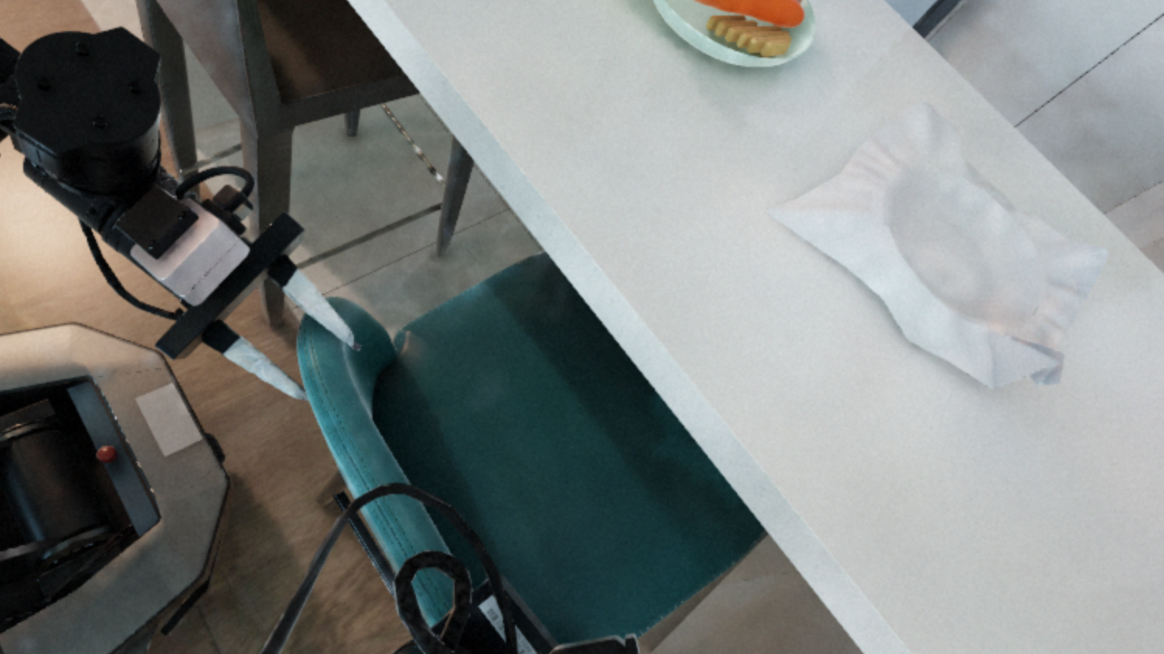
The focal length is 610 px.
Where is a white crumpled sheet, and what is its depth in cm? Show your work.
Pixel: (897, 190)
Opposite edges: (848, 163), (1061, 339)
Span in pixels = √((1061 − 848)² + (339 − 163)²) = 276 px
True span ≈ 23.7 cm
Distance from the camera = focal length × true span / span in pixels = 610 × 23.7 / 276 = 52.4 cm
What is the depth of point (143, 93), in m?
0.304
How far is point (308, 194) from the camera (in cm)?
142.1
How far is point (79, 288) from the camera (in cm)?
120.3
